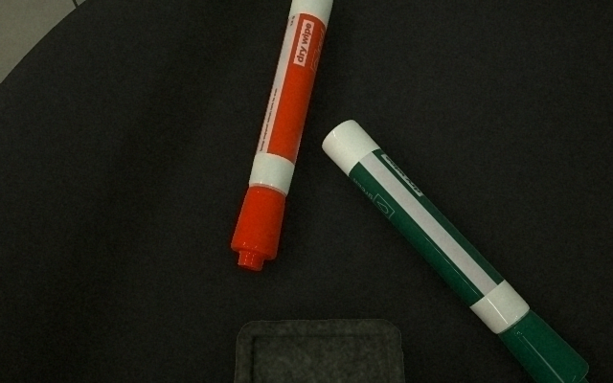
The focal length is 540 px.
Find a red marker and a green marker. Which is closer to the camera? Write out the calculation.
Red marker: pixel (306, 24), depth ≈ 21.8 cm
Green marker: pixel (450, 259), depth ≈ 18.3 cm
Depths: 18.3 < 21.8
Closer: green marker
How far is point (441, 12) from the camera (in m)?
0.237
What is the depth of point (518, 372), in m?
0.183
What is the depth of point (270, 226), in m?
0.191
